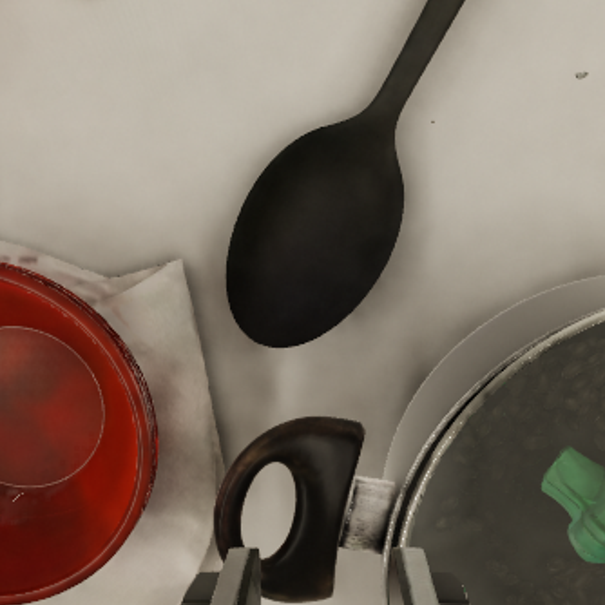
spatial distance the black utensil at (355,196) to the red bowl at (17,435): 212 mm
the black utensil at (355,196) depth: 372 mm
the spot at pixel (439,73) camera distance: 362 mm
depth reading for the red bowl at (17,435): 384 mm
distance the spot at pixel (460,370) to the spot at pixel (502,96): 141 mm
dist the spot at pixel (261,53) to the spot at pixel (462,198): 120 mm
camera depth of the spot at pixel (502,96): 362 mm
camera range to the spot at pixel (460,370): 310 mm
